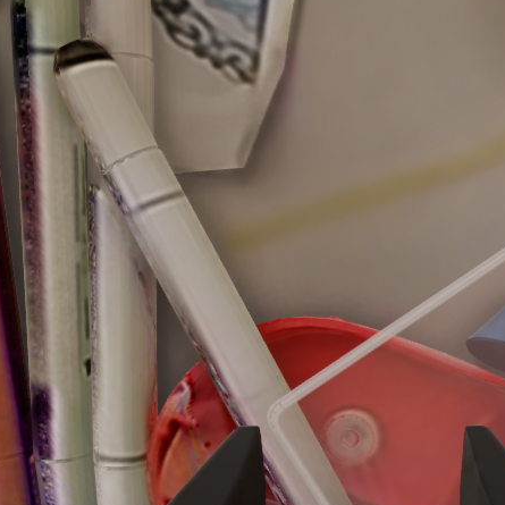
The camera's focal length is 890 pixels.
To line up with the marker at (10, 494), the gripper must shift left.
The left/right displacement of the white marker at (188, 293) relative to the tool tip is 3.7 cm left.
The white marker at (188, 293) lies ahead of the gripper tips, along the gripper axis, by 6.3 cm.
Depth-wise, along the approach, the marker at (10, 494) lies in front of the fingers by 5.4 cm.
The off-center distance of the spot at (92, 250) from the gripper centerline is 6.1 cm left.
